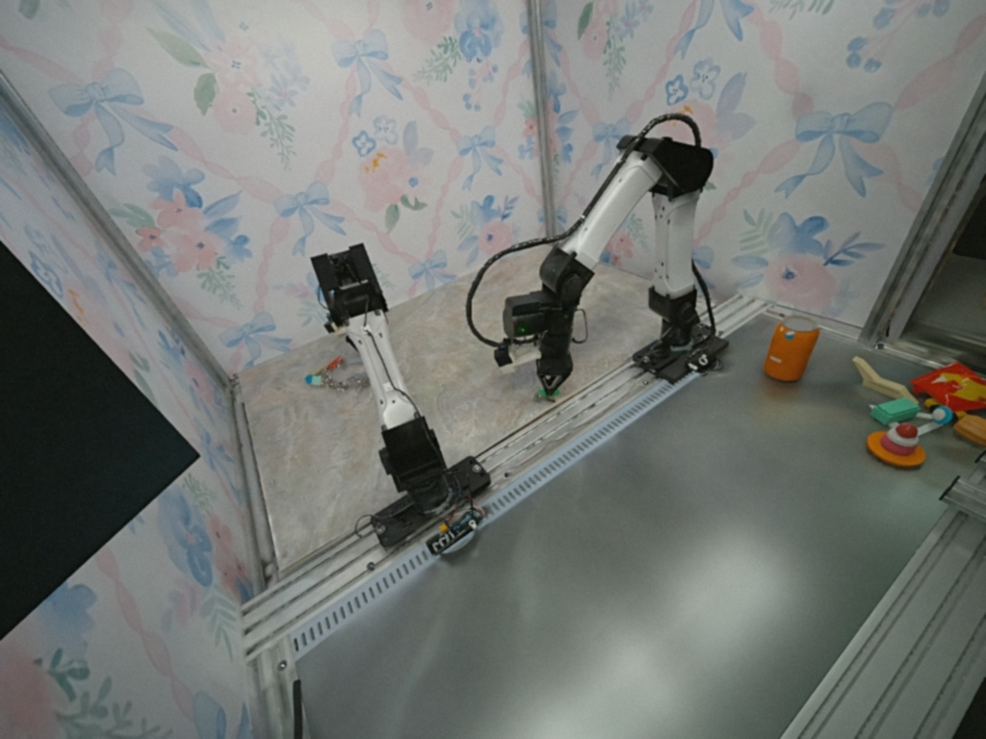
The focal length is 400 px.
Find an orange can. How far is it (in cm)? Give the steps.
Location: (798, 344)
Edge pixels: (778, 379), (803, 315)
Apparent size = sqrt((803 - 778)^2 + (379 - 315)^2) = 69 px
Real size ≈ 12.4 cm
Depth = focal length * real size / apparent size = 400 * 12.4 / 69 = 71.9 cm
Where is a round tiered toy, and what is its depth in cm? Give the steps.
Location: (886, 446)
Edge pixels: (890, 430), (901, 465)
Apparent size = sqrt((901 - 890)^2 + (465 - 430)^2) = 37 px
Real size ≈ 5.2 cm
Depth = focal length * real size / apparent size = 400 * 5.2 / 37 = 56.2 cm
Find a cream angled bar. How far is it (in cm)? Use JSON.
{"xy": [893, 387], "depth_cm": 69.4}
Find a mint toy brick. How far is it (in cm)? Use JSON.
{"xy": [889, 414], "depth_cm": 64.8}
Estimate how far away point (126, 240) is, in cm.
89.3
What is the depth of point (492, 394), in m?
0.884
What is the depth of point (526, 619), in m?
0.522
